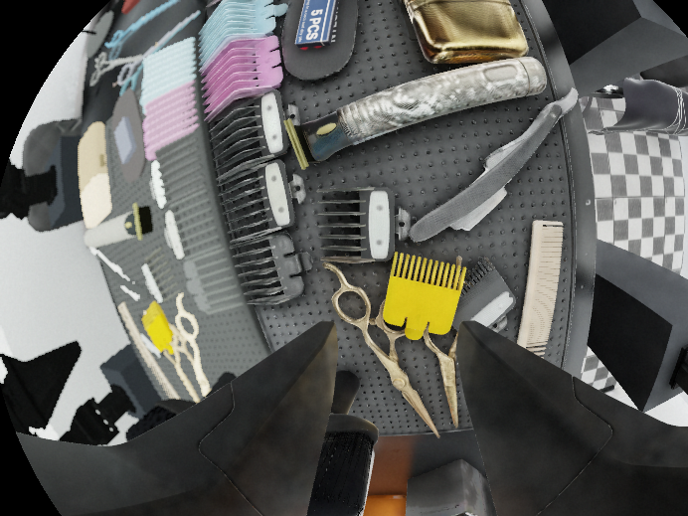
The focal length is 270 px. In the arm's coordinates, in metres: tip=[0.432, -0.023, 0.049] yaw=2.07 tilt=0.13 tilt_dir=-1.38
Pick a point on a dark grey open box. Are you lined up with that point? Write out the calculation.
Dark grey open box: at (437, 510)
Spot straight below the gripper: (409, 248)
Error right in the picture ≈ 0.048 m
Error up in the picture ≈ -0.255 m
Picture right, in the arm's axes = (cos(yaw), sin(yaw)) = (cos(2.07), sin(2.07)) = (-0.479, 0.878)
Picture up, in the arm's axes = (-sin(yaw), cos(yaw)) = (-0.878, -0.479)
Move = error right · picture right + error up · picture up = 0.048 · (-0.479, 0.878) + (-0.255) · (-0.878, -0.479) = (0.201, 0.164) m
New position = tip + move = (0.432, -0.023) + (0.201, 0.164) = (0.633, 0.141) m
Length of the move = √(0.201² + 0.164²) = 0.259 m
Lined up (within 0.02 m)? 0.259 ≥ 0.02, so no
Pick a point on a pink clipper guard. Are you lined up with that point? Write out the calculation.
Pink clipper guard: at (235, 70)
Spot straight below the gripper: (409, 248)
Error right in the picture ≈ -0.117 m
Error up in the picture ≈ 0.134 m
Picture right, in the arm's axes = (cos(yaw), sin(yaw)) = (cos(2.07), sin(2.07)) = (-0.479, 0.878)
Picture up, in the arm's axes = (-sin(yaw), cos(yaw)) = (-0.878, -0.479)
Move = error right · picture right + error up · picture up = -0.117 · (-0.479, 0.878) + 0.134 · (-0.878, -0.479) = (-0.062, -0.167) m
New position = tip + move = (0.432, -0.023) + (-0.062, -0.167) = (0.370, -0.190) m
Length of the move = √((-0.062)² + (-0.167)²) = 0.178 m
Lined up (within 0.02 m)? 0.178 ≥ 0.02, so no
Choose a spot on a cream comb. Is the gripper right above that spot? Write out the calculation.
Cream comb: at (537, 325)
Spot straight below the gripper: (409, 248)
Error right in the picture ≈ 0.100 m
Error up in the picture ≈ -0.051 m
Picture right, in the arm's axes = (cos(yaw), sin(yaw)) = (cos(2.07), sin(2.07)) = (-0.479, 0.878)
Picture up, in the arm's axes = (-sin(yaw), cos(yaw)) = (-0.878, -0.479)
Move = error right · picture right + error up · picture up = 0.100 · (-0.479, 0.878) + (-0.051) · (-0.878, -0.479) = (-0.003, 0.112) m
New position = tip + move = (0.432, -0.023) + (-0.003, 0.112) = (0.429, 0.089) m
Length of the move = √((-0.003)² + 0.112²) = 0.112 m
Lined up (within 0.02 m)? 0.112 ≥ 0.02, so no
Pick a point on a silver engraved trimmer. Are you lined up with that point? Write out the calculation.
Silver engraved trimmer: at (429, 102)
Spot straight below the gripper: (409, 248)
Error right in the picture ≈ 0.011 m
Error up in the picture ≈ 0.089 m
Picture right, in the arm's axes = (cos(yaw), sin(yaw)) = (cos(2.07), sin(2.07)) = (-0.479, 0.878)
Picture up, in the arm's axes = (-sin(yaw), cos(yaw)) = (-0.878, -0.479)
Move = error right · picture right + error up · picture up = 0.011 · (-0.479, 0.878) + 0.089 · (-0.878, -0.479) = (-0.083, -0.033) m
New position = tip + move = (0.432, -0.023) + (-0.083, -0.033) = (0.349, -0.056) m
Length of the move = √((-0.083)² + (-0.033)²) = 0.089 m
Lined up (within 0.02 m)? 0.089 ≥ 0.02, so no
